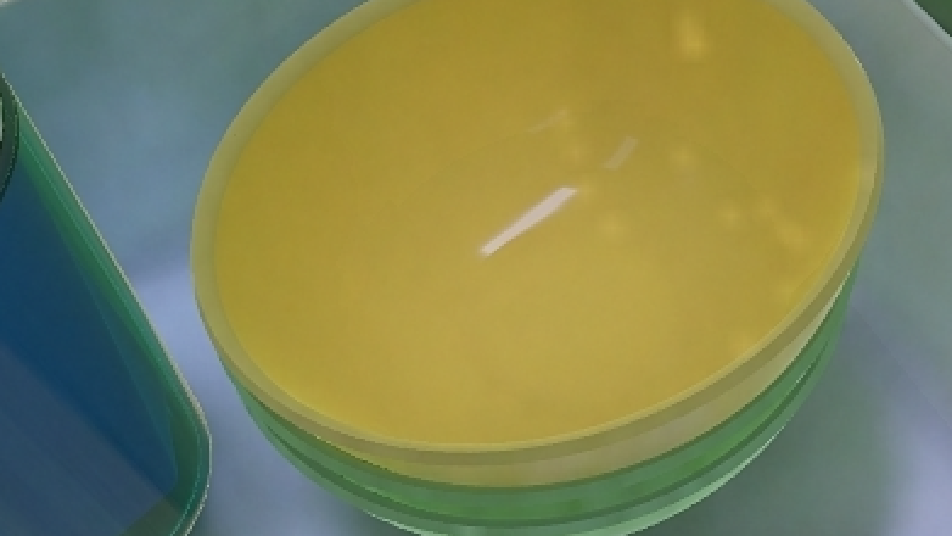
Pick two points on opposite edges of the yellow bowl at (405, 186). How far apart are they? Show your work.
Physical span ≈ 11.7 cm
Edges: (194, 301), (883, 129)
Span in pixels = sqrt((883 - 194)^2 + (301 - 129)^2) = 710 px
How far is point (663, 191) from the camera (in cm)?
23.8
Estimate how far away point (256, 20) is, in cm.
25.6
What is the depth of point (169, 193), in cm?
27.7
